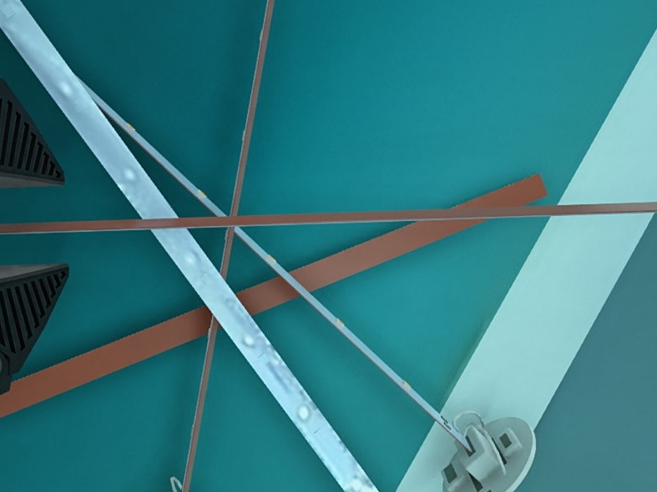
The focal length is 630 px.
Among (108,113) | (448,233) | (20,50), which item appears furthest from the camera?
(448,233)

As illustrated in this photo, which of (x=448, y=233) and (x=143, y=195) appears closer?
(x=143, y=195)

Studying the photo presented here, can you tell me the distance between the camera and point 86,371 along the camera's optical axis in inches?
8.31

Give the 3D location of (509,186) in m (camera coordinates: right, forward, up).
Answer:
(0.072, 0.262, 0.024)

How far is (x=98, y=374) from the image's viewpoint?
8.35 inches

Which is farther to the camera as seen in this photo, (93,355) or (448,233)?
(448,233)

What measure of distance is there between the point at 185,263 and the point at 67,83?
6.7 cm

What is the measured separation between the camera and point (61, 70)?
18.8cm

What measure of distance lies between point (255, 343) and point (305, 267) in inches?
1.46

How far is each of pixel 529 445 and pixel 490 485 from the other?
0.020 meters

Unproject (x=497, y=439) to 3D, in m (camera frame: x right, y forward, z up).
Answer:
(0.062, 0.243, -0.072)

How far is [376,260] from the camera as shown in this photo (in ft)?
0.800

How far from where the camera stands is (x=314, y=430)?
8.74 inches

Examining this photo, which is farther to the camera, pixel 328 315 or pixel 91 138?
pixel 328 315

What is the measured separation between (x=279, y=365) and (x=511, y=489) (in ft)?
0.291

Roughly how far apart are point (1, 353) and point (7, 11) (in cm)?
10.3

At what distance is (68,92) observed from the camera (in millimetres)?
189

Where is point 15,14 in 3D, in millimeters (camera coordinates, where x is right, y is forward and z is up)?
(-95, 183, 70)

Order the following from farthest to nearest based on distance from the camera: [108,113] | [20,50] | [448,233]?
[448,233] → [108,113] → [20,50]

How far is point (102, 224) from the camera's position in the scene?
0.191 meters

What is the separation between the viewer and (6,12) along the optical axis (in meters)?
0.181

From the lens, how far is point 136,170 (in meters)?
0.198
